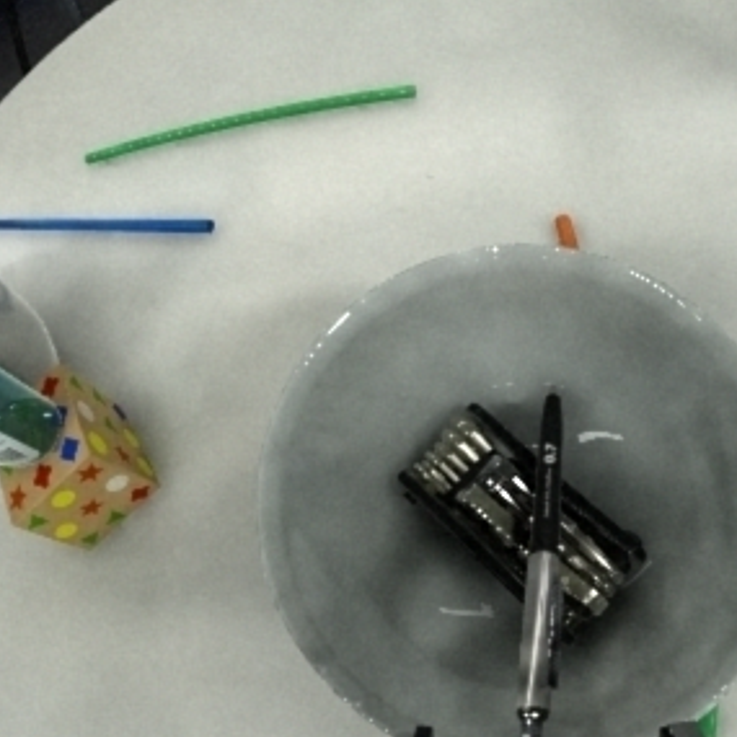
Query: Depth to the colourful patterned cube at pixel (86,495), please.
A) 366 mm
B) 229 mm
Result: B
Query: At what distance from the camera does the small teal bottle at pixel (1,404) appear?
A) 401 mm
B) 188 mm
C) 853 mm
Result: B
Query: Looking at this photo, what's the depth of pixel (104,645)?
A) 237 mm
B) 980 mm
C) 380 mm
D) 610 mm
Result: A
